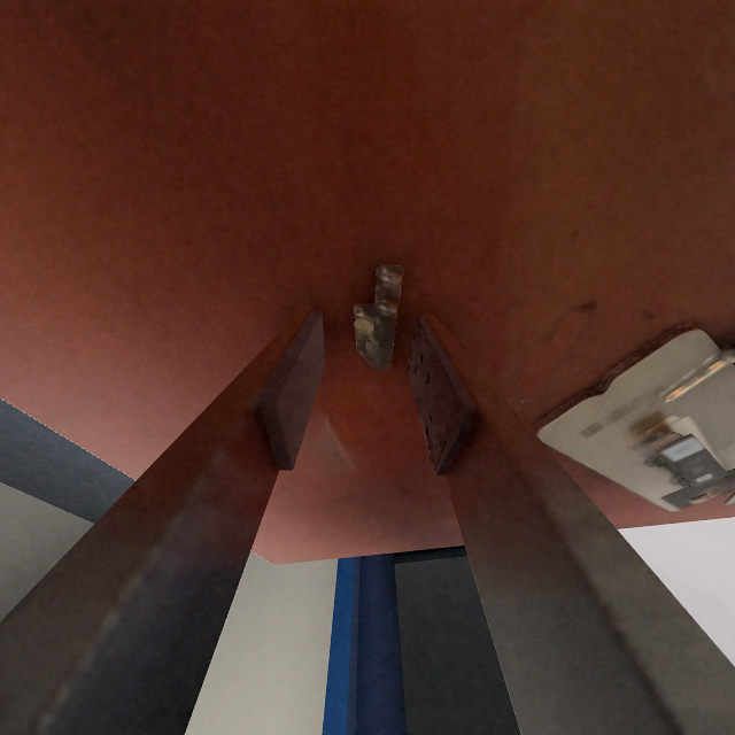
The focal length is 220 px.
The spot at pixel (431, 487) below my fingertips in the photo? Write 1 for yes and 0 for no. 1
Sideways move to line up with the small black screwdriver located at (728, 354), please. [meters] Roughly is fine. right: 0.14
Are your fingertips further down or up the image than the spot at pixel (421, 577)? up
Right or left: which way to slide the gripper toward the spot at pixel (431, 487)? right
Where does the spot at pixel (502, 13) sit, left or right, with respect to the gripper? right
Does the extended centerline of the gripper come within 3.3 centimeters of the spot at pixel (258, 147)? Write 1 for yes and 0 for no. 0
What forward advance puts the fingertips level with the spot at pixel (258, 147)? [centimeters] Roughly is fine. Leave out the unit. 1
